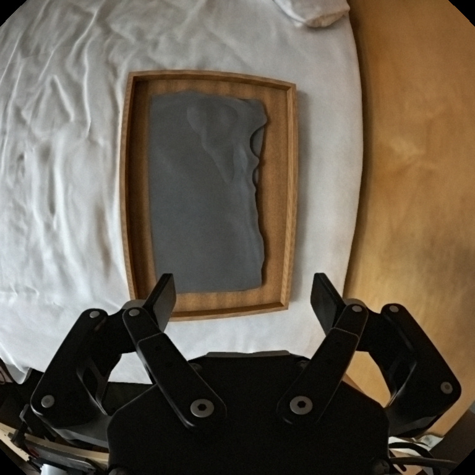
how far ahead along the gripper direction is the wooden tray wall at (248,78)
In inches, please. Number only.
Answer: 7.4
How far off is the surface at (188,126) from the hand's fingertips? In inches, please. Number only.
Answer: 9.0
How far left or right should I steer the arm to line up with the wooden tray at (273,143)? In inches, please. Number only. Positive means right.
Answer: 2.0
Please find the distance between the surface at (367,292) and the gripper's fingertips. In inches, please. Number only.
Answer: 15.2
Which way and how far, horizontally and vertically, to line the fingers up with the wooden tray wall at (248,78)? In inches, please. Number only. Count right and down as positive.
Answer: 0.5, -8.3
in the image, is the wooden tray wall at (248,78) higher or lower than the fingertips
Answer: Higher
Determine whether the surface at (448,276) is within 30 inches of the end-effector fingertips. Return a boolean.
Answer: True
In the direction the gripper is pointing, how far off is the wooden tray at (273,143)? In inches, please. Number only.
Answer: 8.0
